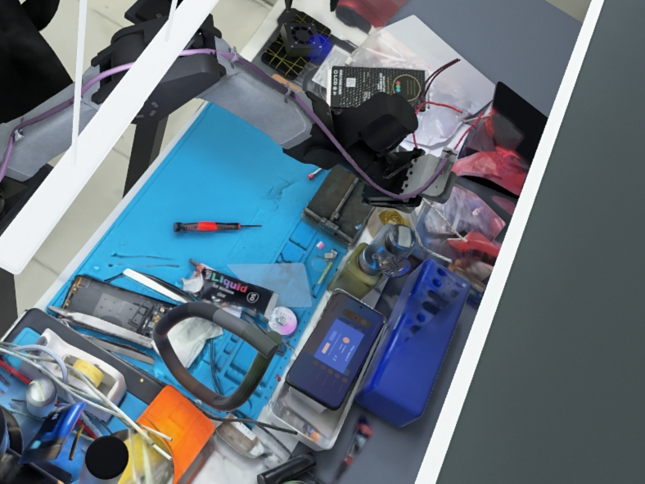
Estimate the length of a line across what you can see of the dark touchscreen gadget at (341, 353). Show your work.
Real span ~ 8.4 cm
Endpoints: (310, 335), (361, 365)
Span in the image = sqrt((361 - 310)**2 + (365 - 335)**2) = 59 px
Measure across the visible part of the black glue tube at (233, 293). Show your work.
Real span ~ 11.1 cm
Endpoints: (203, 284), (274, 307)
Span in the image = sqrt((274 - 203)**2 + (307 - 284)**2) = 75 px
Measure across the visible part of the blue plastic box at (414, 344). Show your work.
Real span ~ 25.0 cm
Endpoints: (383, 418), (448, 269)
Span in the image = sqrt((448 - 383)**2 + (418 - 269)**2) = 163 px
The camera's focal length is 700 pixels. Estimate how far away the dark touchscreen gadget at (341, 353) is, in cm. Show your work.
Depth = focal length * real span / span in the image = 700 * 8.4 / 59 = 99.7 cm
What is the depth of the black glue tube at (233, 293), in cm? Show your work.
Depth = focal length * real span / span in the image = 700 * 11.1 / 75 = 103.6 cm
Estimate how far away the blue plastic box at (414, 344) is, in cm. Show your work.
Depth = focal length * real span / span in the image = 700 * 25.0 / 163 = 107.4 cm
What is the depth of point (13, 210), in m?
1.012
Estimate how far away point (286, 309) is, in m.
1.051
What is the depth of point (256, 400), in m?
0.983
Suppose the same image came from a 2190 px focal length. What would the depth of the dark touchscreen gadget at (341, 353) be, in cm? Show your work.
Depth = focal length * real span / span in the image = 2190 * 8.4 / 59 = 311.8 cm
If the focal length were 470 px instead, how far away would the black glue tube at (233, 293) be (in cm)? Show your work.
Depth = focal length * real span / span in the image = 470 * 11.1 / 75 = 69.6 cm
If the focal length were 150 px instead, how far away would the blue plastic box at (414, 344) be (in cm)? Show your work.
Depth = focal length * real span / span in the image = 150 * 25.0 / 163 = 23.0 cm
